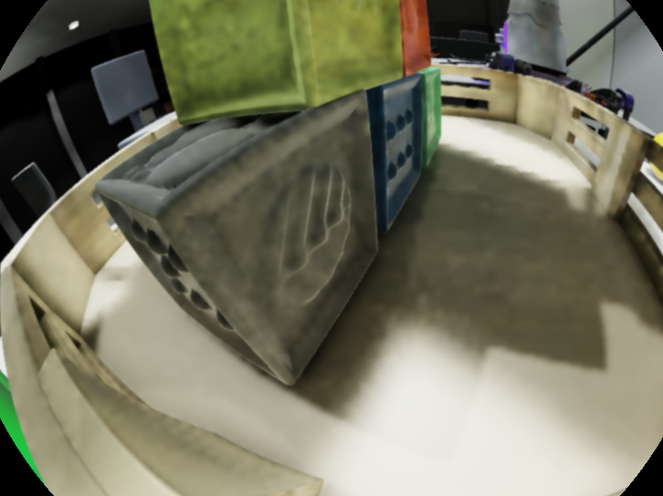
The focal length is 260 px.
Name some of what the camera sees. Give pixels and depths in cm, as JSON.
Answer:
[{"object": "gray block", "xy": [267, 223], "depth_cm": 4.3}]

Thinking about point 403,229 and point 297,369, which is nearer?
point 297,369

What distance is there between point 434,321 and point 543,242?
6.2 cm

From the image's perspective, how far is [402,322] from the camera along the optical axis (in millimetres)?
70

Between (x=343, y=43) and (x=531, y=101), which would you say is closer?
(x=343, y=43)

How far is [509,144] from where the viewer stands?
0.486ft

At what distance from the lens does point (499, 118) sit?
0.605 feet

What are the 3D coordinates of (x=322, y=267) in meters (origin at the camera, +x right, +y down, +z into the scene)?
(-0.002, 0.005, 0.062)

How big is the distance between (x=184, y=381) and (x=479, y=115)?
27.4cm

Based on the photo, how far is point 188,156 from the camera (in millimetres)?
38

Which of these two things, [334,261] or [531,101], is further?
[531,101]

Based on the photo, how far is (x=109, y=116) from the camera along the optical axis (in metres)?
0.991

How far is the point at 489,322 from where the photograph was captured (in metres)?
0.064

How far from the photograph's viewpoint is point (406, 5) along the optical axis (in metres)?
0.070

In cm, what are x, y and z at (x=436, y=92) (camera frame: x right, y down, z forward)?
(6.7, -10.0, 13.8)

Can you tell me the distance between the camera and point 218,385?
6.3 cm

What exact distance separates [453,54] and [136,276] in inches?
45.21

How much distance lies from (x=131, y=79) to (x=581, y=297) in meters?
1.971
